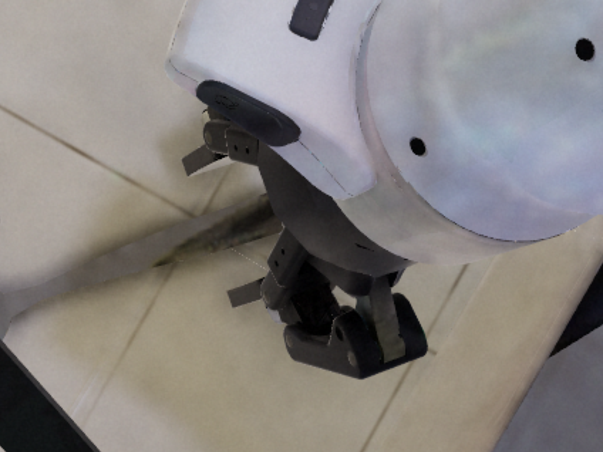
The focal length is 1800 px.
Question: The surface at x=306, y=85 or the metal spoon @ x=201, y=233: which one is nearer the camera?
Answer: the surface at x=306, y=85

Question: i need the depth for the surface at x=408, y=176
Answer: 49.0 centimetres

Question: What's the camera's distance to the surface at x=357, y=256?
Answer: 57.1 centimetres

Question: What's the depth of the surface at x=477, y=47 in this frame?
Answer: 43.7 centimetres

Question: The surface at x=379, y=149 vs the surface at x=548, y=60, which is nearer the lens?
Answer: the surface at x=548, y=60

